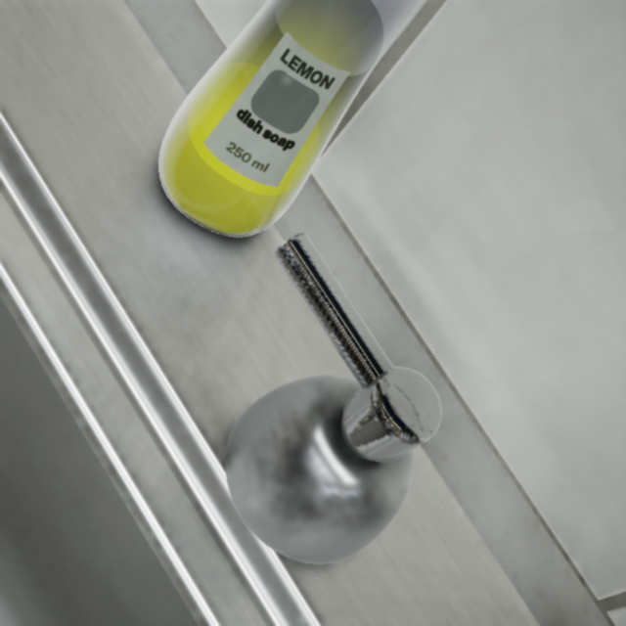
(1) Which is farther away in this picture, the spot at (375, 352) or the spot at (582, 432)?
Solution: the spot at (582, 432)
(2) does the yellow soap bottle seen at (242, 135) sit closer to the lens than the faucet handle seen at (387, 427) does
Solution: no
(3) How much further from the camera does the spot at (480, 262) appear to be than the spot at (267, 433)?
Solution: approximately 4.7 centimeters
